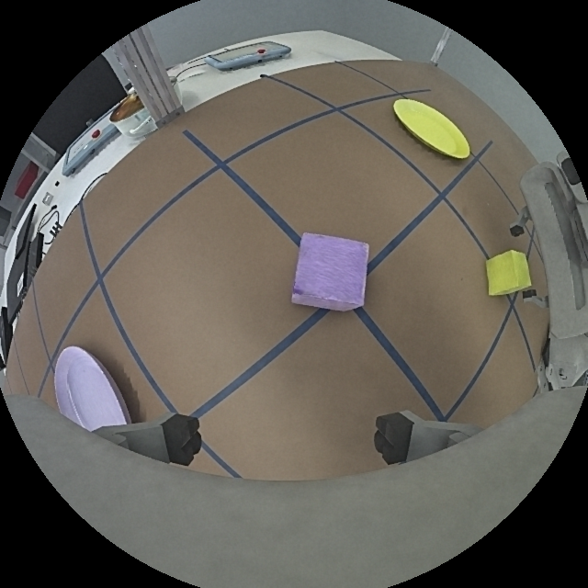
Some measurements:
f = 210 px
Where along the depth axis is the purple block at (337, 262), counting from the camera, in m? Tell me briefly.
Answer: Depth: 0.174 metres.
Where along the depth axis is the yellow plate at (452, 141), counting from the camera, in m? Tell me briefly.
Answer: Depth: 0.283 metres.
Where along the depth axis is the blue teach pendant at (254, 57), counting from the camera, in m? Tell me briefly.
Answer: Depth: 0.380 metres.
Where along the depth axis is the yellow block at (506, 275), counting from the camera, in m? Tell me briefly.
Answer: Depth: 0.200 metres.
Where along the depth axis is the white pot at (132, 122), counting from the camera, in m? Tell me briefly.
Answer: Depth: 0.289 metres.
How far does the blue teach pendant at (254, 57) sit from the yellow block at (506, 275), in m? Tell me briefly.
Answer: Looks like 0.904 metres.
